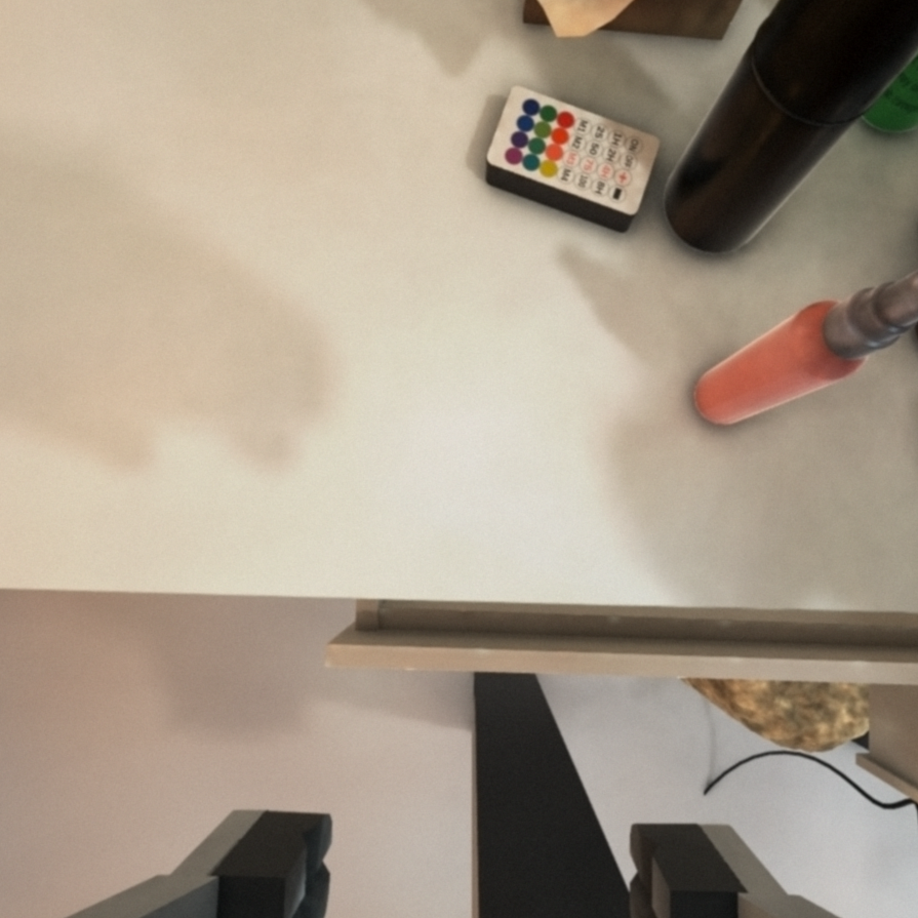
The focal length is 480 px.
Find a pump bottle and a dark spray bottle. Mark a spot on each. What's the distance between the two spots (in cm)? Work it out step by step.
Pump bottle: pixel (756, 376), depth ≈ 19.1 cm
Dark spray bottle: pixel (848, 20), depth ≈ 14.4 cm
Offset across the image ≈ 9.6 cm
Depth offset = 19.1 - 14.4 = 4.7 cm
Distance = sqrt(offset across the image^2 + depth offset^2) = sqrt(9.6^2 + 4.7^2) = 10.7 cm
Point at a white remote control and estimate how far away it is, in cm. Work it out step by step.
Location: (562, 151)
Edge pixels: (494, 132), (646, 187)
Span in pixels = sqrt((646 - 494)^2 + (187 - 132)^2) = 162 px
True span ≈ 7.8 cm
Distance from the camera = focal length * true span / span in pixels = 480 * 7.8 / 162 = 23.1 cm
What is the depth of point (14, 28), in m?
0.238
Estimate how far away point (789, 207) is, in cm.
25.1
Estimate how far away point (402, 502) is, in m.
0.235
